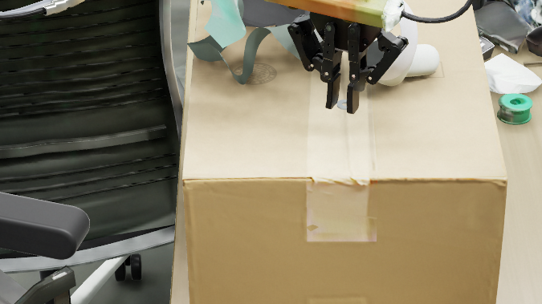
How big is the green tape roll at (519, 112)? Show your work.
Actual size ≈ 4.3 cm
Edge pixels: (499, 108), (529, 110)
Size in the image = √((529 − 499)² + (110 − 108)²) = 30 px
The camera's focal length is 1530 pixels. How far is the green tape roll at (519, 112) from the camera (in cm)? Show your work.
Depth = focal length × actual size / size in the image = 1530 × 4.3 / 30 = 219.3 cm
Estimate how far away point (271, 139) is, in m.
1.718
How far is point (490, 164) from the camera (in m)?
1.665
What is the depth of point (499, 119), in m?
2.217
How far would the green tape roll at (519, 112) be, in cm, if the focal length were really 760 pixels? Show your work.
Depth = focal length × actual size / size in the image = 760 × 4.3 / 30 = 108.9 cm
